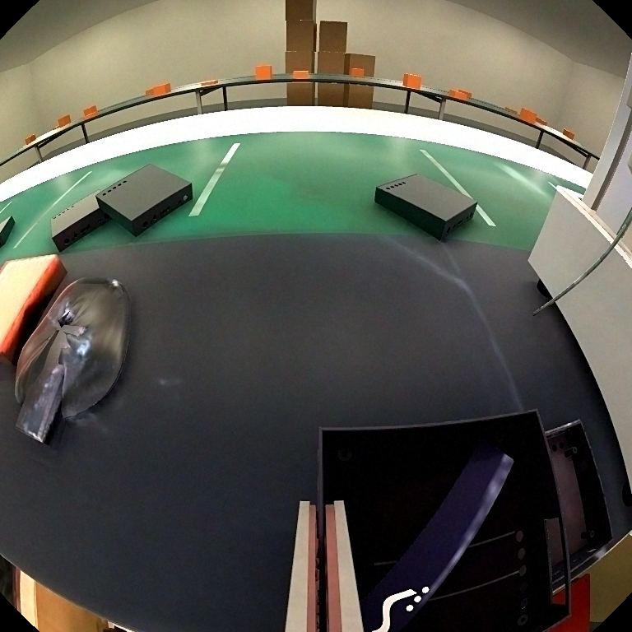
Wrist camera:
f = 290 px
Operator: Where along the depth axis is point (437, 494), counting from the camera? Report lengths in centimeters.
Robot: About 10.3 cm.
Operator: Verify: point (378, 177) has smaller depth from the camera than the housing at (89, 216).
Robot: No.
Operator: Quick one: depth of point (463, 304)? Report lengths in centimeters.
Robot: About 25.5 cm.
